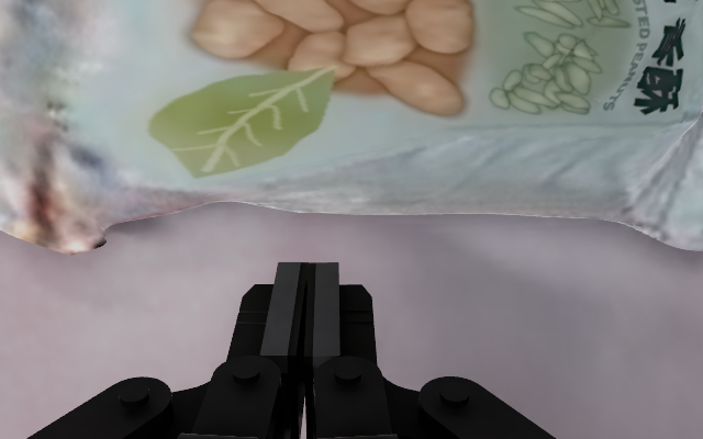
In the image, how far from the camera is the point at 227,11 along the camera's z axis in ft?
0.614

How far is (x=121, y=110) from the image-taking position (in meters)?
0.200

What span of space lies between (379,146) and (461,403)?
0.079 metres

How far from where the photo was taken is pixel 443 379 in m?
0.142

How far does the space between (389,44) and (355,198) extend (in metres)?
0.043

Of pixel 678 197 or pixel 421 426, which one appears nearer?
pixel 421 426

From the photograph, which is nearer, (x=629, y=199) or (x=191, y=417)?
(x=191, y=417)

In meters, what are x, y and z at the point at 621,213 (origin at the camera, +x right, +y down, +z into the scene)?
(0.072, -0.002, 0.219)

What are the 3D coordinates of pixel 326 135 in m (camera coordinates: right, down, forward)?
(-0.006, -0.020, 0.196)

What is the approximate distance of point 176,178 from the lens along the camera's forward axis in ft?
0.667

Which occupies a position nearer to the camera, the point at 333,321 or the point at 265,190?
the point at 333,321

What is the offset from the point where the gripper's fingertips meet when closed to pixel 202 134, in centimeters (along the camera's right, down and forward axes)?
(-2.7, -4.2, 1.7)

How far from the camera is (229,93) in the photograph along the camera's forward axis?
193mm

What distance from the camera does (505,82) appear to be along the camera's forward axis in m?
0.189

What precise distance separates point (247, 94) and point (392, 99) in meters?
0.034

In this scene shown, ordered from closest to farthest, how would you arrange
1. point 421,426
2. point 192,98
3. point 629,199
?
point 421,426, point 192,98, point 629,199

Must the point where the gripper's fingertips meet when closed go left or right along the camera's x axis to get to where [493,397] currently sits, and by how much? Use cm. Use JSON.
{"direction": "right", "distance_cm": 3.3}

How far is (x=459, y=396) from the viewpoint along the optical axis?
0.135 meters

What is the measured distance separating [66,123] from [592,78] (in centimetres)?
12.9

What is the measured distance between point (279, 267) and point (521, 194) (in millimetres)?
72

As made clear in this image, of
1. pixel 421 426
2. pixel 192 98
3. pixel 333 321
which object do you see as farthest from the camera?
pixel 192 98

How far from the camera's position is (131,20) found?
0.633 feet

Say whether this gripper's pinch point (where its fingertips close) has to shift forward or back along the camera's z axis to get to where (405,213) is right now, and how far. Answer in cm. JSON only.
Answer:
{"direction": "forward", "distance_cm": 3.9}

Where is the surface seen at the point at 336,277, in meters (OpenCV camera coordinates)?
(-0.003, 0.012, 0.174)

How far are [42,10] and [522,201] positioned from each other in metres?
0.130

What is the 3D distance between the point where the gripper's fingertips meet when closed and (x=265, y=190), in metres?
0.041

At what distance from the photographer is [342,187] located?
207 mm
